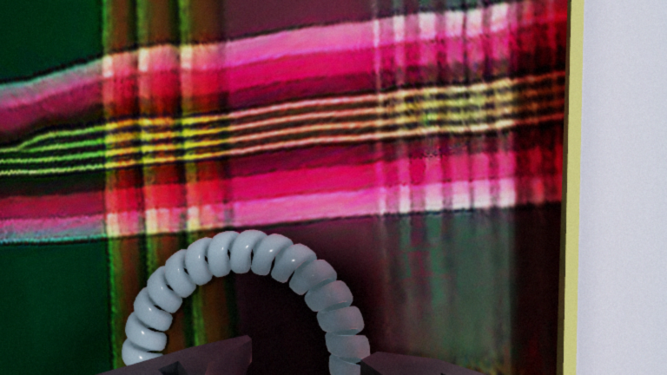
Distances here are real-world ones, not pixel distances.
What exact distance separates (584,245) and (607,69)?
3.4 cm

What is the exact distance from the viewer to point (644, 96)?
5.58 inches

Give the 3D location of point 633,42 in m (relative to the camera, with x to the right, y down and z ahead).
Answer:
(0.057, -0.028, 0.142)

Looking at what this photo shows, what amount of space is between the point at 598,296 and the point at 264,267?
66 mm

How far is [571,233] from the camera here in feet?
0.38

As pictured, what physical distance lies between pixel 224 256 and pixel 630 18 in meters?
0.09

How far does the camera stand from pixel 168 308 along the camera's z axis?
15.7 centimetres

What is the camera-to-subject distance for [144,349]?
164 mm

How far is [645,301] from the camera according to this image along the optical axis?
5.56 inches

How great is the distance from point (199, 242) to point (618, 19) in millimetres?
94

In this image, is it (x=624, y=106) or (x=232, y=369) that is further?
(x=624, y=106)

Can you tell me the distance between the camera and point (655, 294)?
14.1 centimetres

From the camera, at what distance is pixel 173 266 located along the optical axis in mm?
155

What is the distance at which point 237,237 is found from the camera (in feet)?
0.50

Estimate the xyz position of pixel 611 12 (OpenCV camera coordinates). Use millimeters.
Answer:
(53, -34, 143)

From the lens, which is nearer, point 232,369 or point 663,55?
point 232,369

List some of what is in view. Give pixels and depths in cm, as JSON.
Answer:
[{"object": "spiral hair tie", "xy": [307, 262], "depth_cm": 15.5}]
